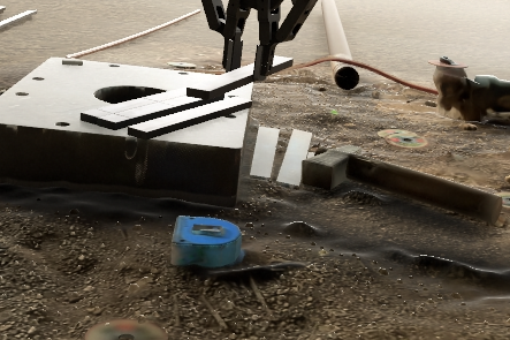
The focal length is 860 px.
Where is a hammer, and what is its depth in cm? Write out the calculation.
Position in the image: (463, 196)
Edge pixels: (302, 160), (502, 200)
Size in pixels = sqrt((502 - 302)^2 + (200 - 160)^2) = 204 px
Physical size: about 22.2 cm
Distance = focal length * physical size / size in pixels = 860 * 22.2 / 204 = 93.6 cm
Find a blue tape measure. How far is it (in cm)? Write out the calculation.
Position in the image: (202, 244)
Edge pixels: (171, 239), (241, 244)
Size in pixels = sqrt((241 - 171)^2 + (244 - 239)^2) = 70 px
Physical size: about 6.4 cm
Distance = focal length * physical size / size in pixels = 860 * 6.4 / 70 = 78.6 cm
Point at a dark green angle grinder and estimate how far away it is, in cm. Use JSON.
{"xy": [496, 105], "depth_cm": 135.7}
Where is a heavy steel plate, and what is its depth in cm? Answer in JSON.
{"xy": [22, 146], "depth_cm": 89.2}
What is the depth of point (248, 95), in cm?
112.5
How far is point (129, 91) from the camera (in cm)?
110.8
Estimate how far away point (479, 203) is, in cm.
92.5
